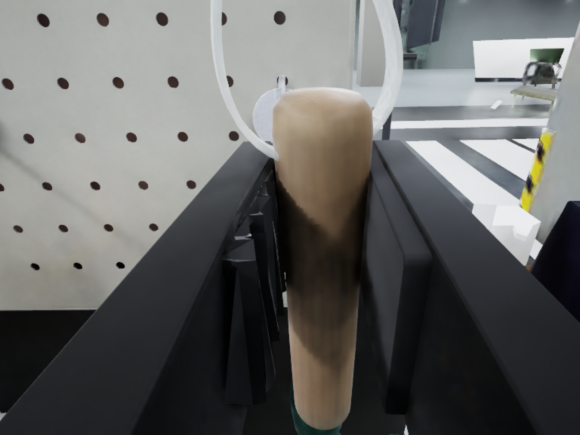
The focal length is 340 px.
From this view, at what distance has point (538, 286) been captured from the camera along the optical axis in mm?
29

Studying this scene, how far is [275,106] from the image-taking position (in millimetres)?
57

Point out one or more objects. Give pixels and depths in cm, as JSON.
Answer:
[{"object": "trowel", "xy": [319, 143], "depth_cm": 5.2}]

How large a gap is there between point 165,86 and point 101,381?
18.9 centimetres

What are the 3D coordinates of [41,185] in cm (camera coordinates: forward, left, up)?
(21.5, 14.9, 1.9)

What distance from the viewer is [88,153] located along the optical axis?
20.5 centimetres

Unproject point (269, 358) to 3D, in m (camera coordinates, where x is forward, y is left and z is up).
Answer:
(0.051, 0.003, -0.021)

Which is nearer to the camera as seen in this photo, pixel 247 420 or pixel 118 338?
pixel 118 338

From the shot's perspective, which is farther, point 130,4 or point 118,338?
point 130,4

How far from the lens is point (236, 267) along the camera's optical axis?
1.45 inches

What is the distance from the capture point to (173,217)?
22.1cm

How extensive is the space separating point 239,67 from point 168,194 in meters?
0.09

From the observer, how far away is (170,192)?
21.3 centimetres

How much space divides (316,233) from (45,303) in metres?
0.28

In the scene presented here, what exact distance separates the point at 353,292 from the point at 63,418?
0.06 meters

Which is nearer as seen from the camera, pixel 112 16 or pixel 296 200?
pixel 296 200

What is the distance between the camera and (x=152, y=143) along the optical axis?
200 mm

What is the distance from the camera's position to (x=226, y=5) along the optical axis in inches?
6.60
